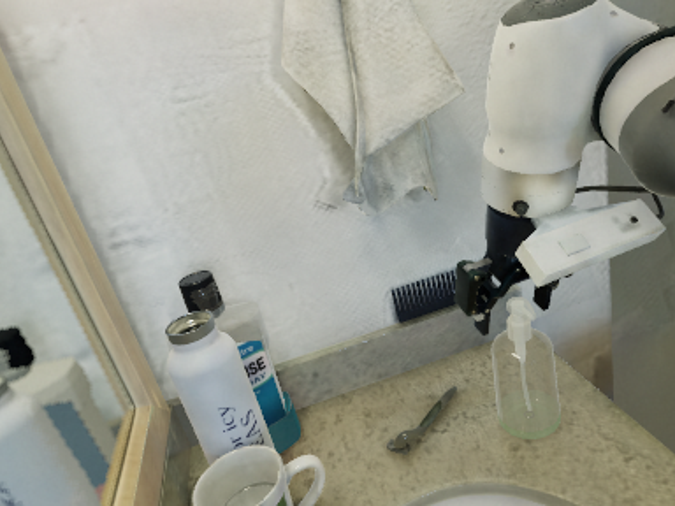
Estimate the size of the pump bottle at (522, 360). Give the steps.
Physical span ≈ 17.9 cm
Edge pixels: (516, 296), (531, 438)
Apparent span = sqrt((531 - 516)^2 + (438 - 296)^2) = 143 px
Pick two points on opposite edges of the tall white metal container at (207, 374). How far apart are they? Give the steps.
Physical span ≈ 15.8 cm
Edge pixels: (185, 314), (236, 449)
Apparent span = sqrt((236 - 185)^2 + (449 - 314)^2) = 144 px
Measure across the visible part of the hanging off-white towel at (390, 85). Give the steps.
Physical span ≈ 14.5 cm
Edge pixels: (328, 114), (447, 60)
Apparent span = sqrt((447 - 328)^2 + (114 - 60)^2) = 131 px
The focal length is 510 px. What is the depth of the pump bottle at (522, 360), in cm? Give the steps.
Distance = focal length * physical span / apparent span = 510 * 17.9 / 143 = 63.8 cm
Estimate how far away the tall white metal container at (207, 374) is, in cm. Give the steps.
Distance = focal length * physical span / apparent span = 510 * 15.8 / 144 = 56.0 cm
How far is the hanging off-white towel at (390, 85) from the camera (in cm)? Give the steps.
Distance = focal length * physical span / apparent span = 510 * 14.5 / 131 = 56.5 cm
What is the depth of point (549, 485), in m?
0.56
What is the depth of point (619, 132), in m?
0.39
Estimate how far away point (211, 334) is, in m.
0.53
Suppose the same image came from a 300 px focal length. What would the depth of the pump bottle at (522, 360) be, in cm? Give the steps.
Distance = focal length * physical span / apparent span = 300 * 17.9 / 143 = 37.6 cm
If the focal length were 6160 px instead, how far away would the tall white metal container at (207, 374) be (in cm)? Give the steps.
Distance = focal length * physical span / apparent span = 6160 * 15.8 / 144 = 675.9 cm
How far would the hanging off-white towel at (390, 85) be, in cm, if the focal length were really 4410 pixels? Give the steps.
Distance = focal length * physical span / apparent span = 4410 * 14.5 / 131 = 488.1 cm
